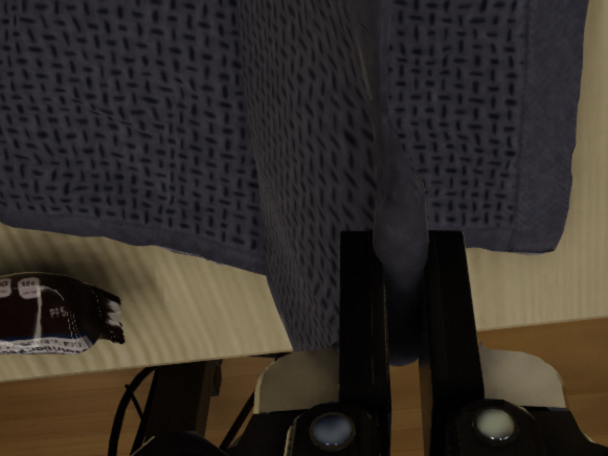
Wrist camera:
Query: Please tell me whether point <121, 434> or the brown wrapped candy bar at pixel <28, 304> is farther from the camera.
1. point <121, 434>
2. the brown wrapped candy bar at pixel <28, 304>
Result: 1. point <121, 434>
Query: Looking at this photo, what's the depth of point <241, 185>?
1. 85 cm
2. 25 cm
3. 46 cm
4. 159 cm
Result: 2. 25 cm
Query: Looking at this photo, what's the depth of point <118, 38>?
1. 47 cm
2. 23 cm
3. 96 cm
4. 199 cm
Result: 2. 23 cm
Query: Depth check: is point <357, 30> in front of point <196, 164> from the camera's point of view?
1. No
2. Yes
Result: 2. Yes
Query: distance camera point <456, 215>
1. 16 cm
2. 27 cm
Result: 2. 27 cm
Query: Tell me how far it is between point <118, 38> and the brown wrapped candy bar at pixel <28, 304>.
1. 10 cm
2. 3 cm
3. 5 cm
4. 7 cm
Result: 1. 10 cm
